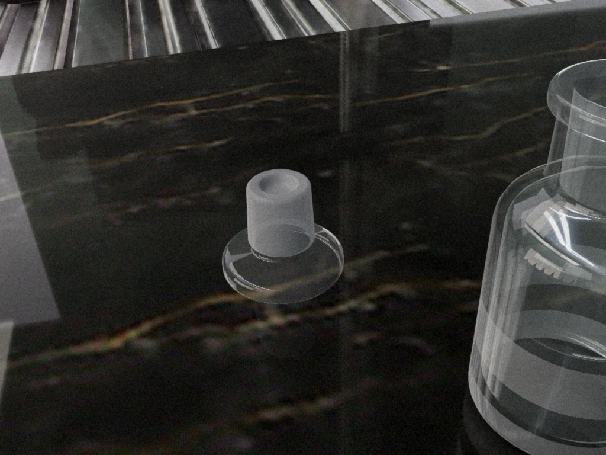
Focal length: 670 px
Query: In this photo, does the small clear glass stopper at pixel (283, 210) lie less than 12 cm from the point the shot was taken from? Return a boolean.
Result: False
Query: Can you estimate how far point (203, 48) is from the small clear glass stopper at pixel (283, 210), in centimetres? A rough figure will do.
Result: 26 cm
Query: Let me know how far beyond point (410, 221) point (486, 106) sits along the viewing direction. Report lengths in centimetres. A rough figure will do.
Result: 7 cm
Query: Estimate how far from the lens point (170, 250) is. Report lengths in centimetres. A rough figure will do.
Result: 22 cm
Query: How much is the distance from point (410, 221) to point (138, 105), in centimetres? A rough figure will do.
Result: 15 cm
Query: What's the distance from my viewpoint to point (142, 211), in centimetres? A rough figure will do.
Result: 24 cm
